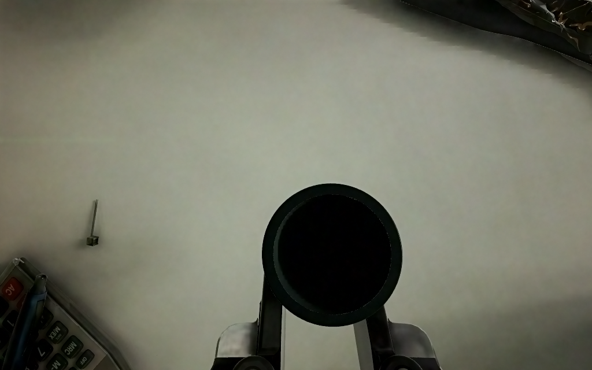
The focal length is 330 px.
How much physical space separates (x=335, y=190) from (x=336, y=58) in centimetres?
15.0

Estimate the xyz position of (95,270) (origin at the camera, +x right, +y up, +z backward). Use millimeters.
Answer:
(-140, -60, -232)

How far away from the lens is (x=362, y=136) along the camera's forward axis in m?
0.209

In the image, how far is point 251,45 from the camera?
208 mm

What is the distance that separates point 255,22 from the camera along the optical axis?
8.14 inches

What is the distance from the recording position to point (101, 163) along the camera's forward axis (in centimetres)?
22.4

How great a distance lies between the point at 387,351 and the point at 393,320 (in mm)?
141

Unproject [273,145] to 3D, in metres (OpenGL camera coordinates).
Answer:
(-0.015, 0.025, -0.214)

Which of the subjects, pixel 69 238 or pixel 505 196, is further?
pixel 69 238

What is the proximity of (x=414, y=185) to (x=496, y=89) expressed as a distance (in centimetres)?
7.4

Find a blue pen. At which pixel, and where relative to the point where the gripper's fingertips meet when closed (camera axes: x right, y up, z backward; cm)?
[23, 344], offset (-18.2, -7.3, -8.6)

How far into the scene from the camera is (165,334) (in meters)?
0.233

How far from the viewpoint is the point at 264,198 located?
21.8 centimetres

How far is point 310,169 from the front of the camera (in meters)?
0.214

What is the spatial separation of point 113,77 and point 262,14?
10.5 centimetres

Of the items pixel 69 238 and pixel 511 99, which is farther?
pixel 69 238

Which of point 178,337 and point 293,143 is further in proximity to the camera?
point 178,337

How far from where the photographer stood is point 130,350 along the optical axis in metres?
0.237
